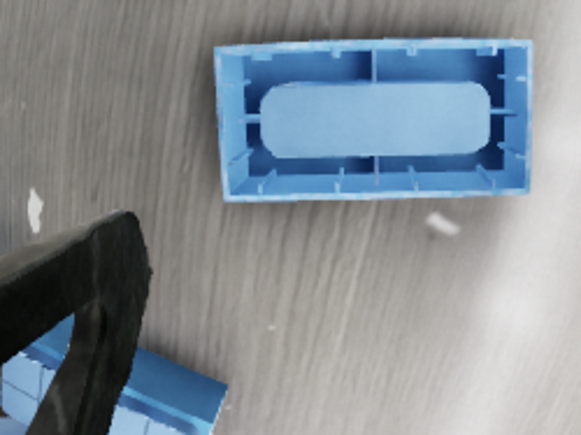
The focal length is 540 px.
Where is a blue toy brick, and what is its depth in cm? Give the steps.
Location: (452, 124)
Edges: (218, 122), (532, 116)
Span in the image = √((532 - 218)² + (122 - 116)²) = 314 px
Physical span ≈ 6.5 cm
Depth = focal length · physical span / span in the image = 540 · 6.5 / 314 = 11.2 cm
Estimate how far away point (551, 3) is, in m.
0.124
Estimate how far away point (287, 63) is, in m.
0.121
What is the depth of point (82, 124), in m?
0.130
